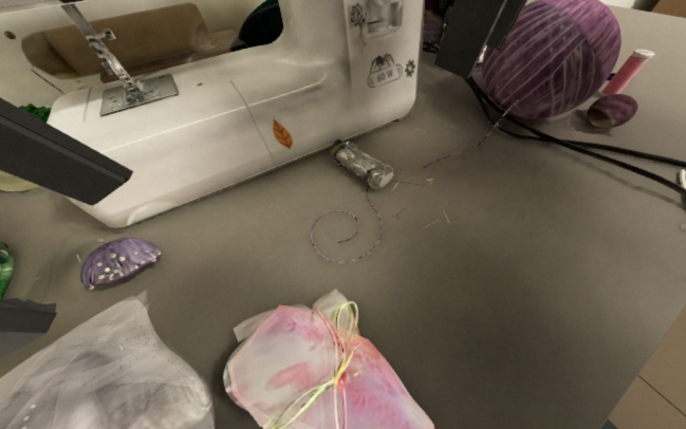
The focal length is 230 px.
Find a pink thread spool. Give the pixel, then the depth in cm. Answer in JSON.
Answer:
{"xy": [613, 87], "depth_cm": 32.0}

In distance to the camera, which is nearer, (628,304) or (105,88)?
(628,304)

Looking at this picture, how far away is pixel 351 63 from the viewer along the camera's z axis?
0.242 m

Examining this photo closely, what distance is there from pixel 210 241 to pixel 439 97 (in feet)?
1.228

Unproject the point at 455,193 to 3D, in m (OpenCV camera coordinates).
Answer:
(0.121, -0.023, 0.246)

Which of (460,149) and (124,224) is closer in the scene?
(124,224)

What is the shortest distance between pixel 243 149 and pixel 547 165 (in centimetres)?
33.9

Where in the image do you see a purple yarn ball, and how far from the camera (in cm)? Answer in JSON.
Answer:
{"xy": [581, 50], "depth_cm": 22.5}

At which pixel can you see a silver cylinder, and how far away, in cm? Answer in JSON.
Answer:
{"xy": [362, 167], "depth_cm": 25.4}

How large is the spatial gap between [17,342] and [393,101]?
0.337 m

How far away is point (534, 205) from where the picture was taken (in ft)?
0.755

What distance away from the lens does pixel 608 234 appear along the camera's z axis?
206 millimetres

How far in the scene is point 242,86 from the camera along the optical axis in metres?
0.246

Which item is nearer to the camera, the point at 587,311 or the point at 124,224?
the point at 587,311

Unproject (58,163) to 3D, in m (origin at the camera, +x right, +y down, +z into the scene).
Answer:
(-0.128, -0.024, 0.111)

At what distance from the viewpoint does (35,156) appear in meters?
0.107

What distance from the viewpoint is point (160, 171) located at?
0.223 meters

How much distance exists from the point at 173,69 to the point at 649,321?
504mm

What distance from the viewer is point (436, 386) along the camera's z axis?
0.153 metres

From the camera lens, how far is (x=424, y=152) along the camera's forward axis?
28.8cm
